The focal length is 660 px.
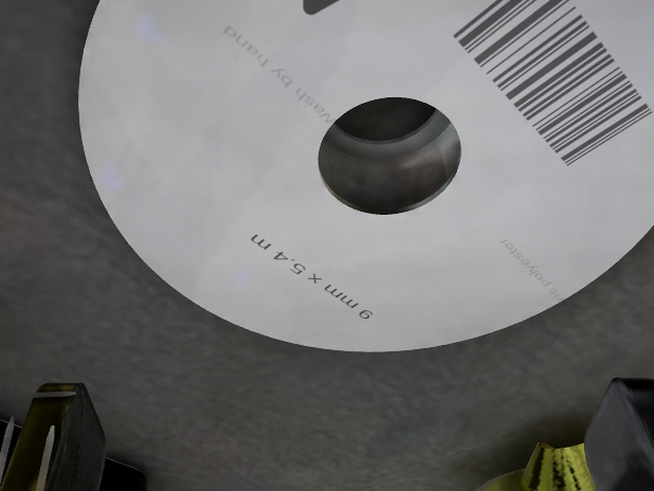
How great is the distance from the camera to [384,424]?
16.9cm

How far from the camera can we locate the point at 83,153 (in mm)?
112

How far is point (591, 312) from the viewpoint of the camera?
141 millimetres

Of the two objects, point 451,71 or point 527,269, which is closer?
point 451,71

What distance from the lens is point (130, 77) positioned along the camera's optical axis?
0.081m

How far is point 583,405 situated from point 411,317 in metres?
0.077

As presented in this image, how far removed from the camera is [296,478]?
18.6 cm

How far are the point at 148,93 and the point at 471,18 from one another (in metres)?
0.040

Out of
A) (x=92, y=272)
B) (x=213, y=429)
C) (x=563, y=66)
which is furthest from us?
(x=213, y=429)

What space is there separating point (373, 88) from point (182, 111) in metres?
0.024

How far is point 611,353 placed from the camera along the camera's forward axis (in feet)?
0.495

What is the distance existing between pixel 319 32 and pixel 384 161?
0.122 ft

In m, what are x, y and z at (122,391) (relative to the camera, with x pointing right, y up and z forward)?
(-0.049, -0.035, 0.158)

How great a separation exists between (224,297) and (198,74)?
0.040m

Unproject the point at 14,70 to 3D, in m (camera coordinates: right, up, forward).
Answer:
(-0.049, 0.028, 0.102)

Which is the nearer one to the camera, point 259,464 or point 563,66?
point 563,66

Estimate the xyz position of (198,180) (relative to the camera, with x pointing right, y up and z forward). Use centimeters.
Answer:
(-1.8, 0.9, 9.1)

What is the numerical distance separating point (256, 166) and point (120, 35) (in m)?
0.024

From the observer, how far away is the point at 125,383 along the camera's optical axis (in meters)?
0.156

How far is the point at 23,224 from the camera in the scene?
122mm

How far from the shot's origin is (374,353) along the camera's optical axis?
150mm

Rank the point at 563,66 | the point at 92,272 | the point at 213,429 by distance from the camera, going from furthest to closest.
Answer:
the point at 213,429, the point at 92,272, the point at 563,66

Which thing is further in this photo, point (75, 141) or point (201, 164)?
point (75, 141)
